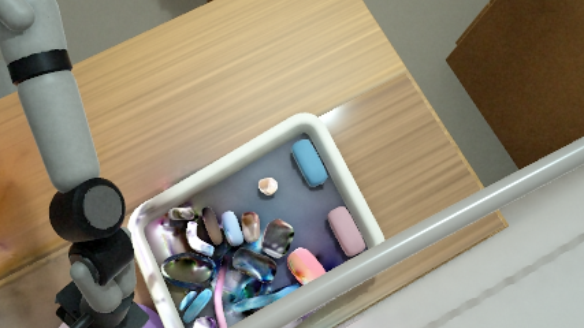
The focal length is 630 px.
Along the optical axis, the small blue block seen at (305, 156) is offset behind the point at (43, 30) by 32.2 cm.
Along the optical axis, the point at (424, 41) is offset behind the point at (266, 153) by 98.7 cm.
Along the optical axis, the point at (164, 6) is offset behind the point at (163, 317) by 103.7 cm.
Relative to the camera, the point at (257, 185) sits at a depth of 96.1 cm.
